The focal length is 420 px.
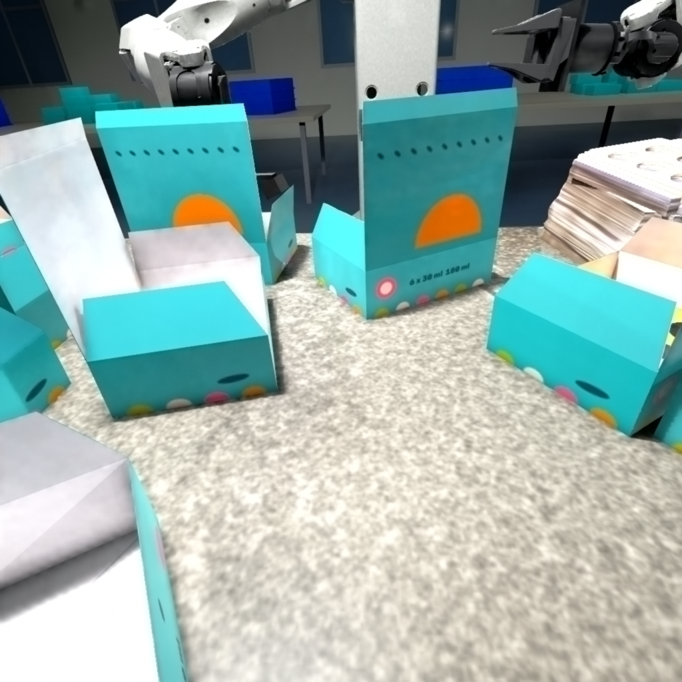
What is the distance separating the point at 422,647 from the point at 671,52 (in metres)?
0.75

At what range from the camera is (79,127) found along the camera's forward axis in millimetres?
407

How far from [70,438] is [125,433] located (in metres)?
0.14

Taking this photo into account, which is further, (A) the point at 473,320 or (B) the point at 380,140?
(A) the point at 473,320

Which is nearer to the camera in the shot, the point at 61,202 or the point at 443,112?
the point at 61,202

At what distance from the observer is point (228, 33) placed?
919mm

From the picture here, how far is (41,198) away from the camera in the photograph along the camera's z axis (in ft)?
1.04

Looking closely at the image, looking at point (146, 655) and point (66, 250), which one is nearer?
point (146, 655)

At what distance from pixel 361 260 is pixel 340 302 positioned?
8.8 cm

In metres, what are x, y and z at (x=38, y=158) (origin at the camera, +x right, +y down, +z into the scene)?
(-0.234, -0.142, 0.324)

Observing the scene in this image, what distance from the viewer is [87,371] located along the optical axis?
0.44m

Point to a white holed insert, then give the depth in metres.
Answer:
[675,143], 0.617 metres

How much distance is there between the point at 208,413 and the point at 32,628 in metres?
0.18

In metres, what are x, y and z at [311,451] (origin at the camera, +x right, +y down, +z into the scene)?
(-0.023, 0.087, 0.328)

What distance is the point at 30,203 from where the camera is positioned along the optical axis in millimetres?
302

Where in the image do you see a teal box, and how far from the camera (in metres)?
(74, 235), 0.361 metres

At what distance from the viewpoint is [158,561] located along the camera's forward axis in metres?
0.23

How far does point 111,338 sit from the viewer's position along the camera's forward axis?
0.34m

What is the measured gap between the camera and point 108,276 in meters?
0.42
